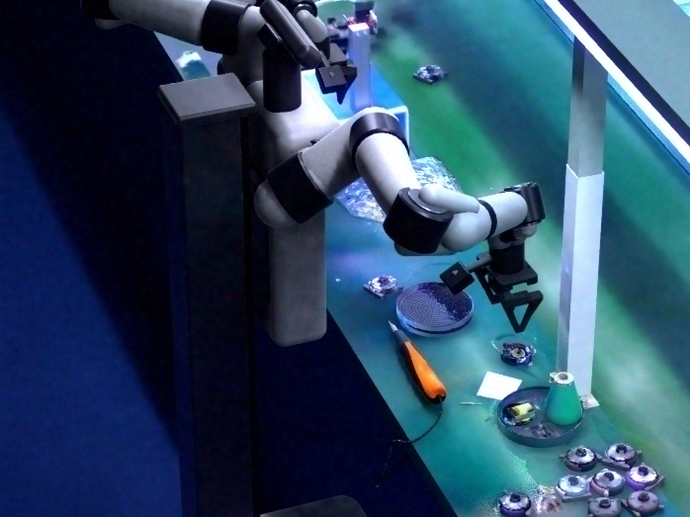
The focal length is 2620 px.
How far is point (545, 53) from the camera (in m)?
5.19
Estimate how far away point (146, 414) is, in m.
5.42
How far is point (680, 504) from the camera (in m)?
4.02
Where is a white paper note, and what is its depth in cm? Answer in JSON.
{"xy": [500, 387], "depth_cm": 425.5}
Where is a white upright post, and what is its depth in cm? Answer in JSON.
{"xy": [587, 220], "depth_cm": 405.2}
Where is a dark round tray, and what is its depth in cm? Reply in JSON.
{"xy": [546, 432], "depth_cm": 414.0}
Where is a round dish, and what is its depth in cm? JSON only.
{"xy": [450, 311], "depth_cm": 440.6}
